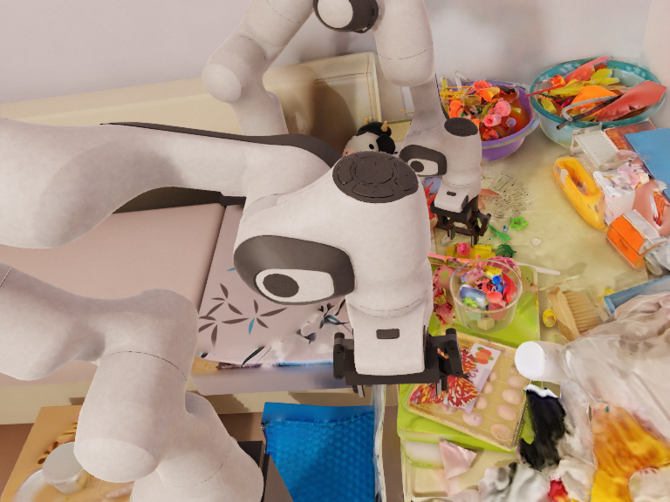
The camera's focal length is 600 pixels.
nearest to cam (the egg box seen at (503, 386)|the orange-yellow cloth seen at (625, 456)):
the orange-yellow cloth
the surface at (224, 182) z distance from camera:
61 cm
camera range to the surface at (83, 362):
171 cm
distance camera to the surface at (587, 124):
165 cm
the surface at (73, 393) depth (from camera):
184 cm
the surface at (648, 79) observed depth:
177 cm
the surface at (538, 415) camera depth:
113 cm
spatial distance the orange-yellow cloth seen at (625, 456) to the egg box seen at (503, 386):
25 cm
